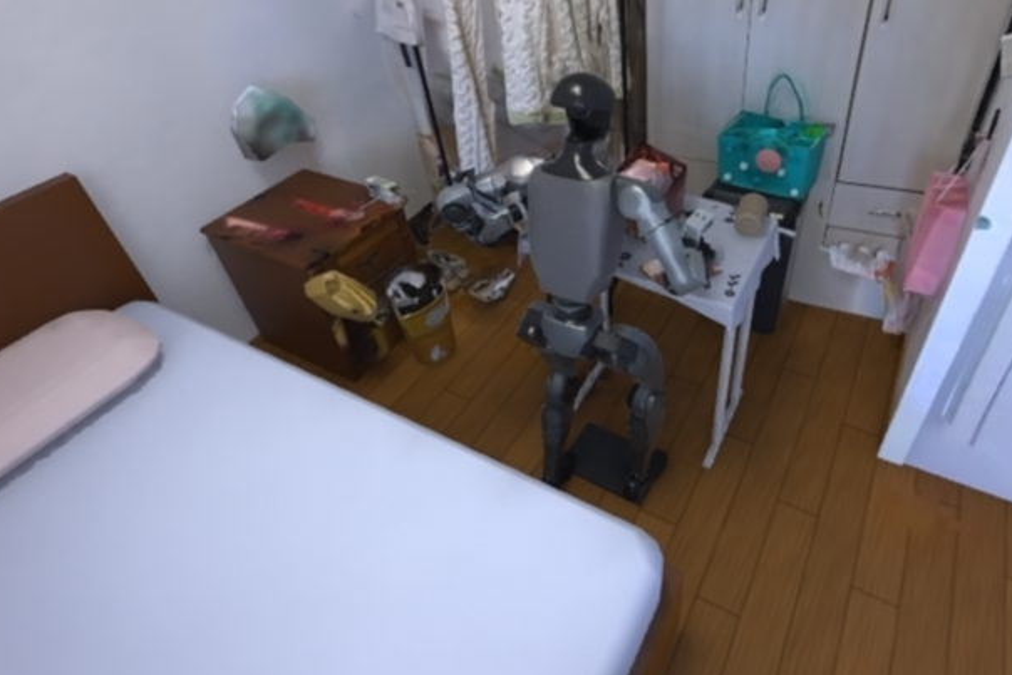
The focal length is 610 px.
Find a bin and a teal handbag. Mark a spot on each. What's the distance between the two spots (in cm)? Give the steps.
Bin: pixel (419, 324), depth ≈ 218.6 cm
Teal handbag: pixel (788, 158), depth ≈ 195.5 cm
Gap in the image plane ≈ 136.5 cm
Depth gap = 218.6 - 195.5 = 23.1 cm
Total distance = √(gap in the image plane² + depth gap²) = √(136.5² + 23.1²) = 138.4 cm
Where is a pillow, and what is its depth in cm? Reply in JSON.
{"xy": [76, 352], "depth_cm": 159.6}
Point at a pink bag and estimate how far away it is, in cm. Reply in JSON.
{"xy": [932, 230], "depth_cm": 165.1}
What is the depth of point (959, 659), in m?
1.496
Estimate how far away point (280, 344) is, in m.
2.419
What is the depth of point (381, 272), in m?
2.250
